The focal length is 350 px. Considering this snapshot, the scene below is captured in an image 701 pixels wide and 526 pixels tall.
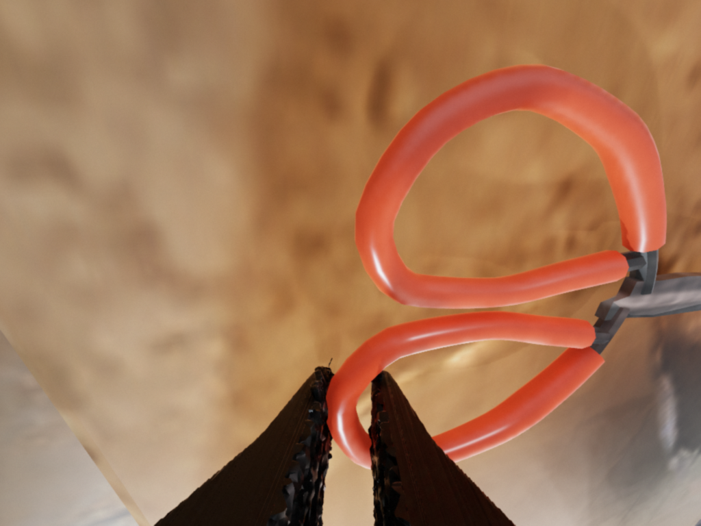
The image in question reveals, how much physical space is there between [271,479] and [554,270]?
0.274 feet

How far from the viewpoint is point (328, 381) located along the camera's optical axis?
0.273ft

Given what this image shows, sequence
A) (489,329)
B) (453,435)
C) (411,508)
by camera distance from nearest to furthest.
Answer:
(411,508), (489,329), (453,435)

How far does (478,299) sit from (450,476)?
42 millimetres

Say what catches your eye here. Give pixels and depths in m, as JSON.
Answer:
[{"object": "red handled shears", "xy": [531, 85], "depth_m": 0.064}]

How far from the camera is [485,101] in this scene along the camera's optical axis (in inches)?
2.43

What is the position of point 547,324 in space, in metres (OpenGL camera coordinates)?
(0.056, -0.018, -0.099)

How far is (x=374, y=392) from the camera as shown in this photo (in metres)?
0.082

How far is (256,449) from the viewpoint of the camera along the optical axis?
0.055 meters

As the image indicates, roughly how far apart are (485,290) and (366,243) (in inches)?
1.39

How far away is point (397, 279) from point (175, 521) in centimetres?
5.0

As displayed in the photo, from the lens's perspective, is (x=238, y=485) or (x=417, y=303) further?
(x=417, y=303)

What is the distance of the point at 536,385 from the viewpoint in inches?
4.60

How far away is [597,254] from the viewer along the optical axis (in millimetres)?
101

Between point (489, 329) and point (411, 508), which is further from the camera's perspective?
point (489, 329)

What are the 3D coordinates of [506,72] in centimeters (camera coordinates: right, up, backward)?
(2.8, 3.4, -6.3)

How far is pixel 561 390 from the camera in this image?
0.375ft

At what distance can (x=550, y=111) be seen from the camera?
0.071 m
